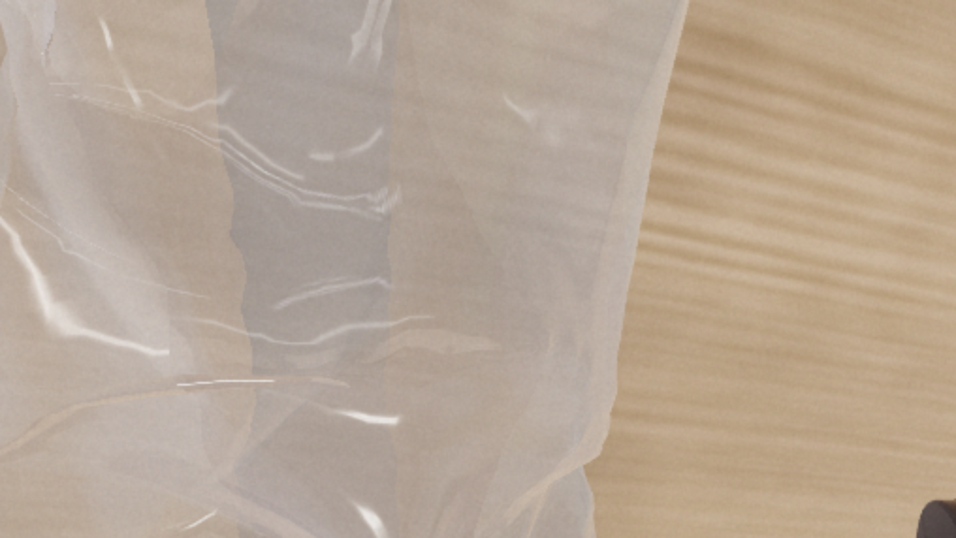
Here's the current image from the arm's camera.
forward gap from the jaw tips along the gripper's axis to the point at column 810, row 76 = 7.0 cm
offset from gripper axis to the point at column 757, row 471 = right: 5.7 cm, down: 5.7 cm
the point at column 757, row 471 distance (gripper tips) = 11.8 cm
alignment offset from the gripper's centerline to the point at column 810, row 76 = right: 5.4 cm, up: 2.6 cm
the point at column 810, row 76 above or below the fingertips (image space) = above
